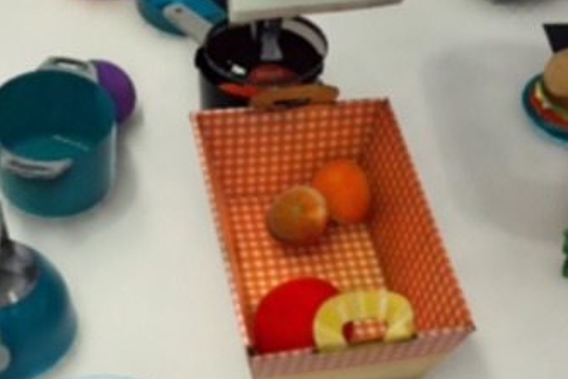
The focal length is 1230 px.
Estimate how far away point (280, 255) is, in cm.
108.3
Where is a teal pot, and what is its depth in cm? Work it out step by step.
Location: (52, 154)
Edge pixels: (50, 56), (50, 218)
Apparent size = 218 - 56 = 162 px
Physical size ≈ 14.8 cm
Depth = focal length · physical size / apparent size = 1230 · 14.8 / 162 = 112.4 cm
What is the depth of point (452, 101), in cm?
122.9
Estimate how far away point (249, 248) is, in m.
1.085
